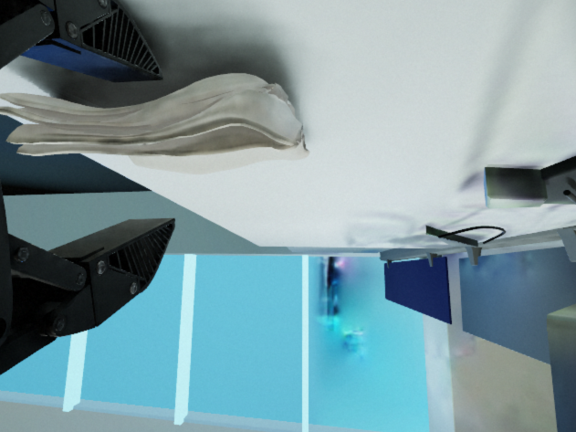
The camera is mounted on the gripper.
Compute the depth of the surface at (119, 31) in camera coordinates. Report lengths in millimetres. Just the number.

135

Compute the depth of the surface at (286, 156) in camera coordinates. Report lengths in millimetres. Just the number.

276

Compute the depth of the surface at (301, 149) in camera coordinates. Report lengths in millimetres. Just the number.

258

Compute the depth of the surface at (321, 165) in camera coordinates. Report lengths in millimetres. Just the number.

364

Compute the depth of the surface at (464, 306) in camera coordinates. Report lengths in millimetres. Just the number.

1523

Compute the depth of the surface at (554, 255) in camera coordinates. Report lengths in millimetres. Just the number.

959

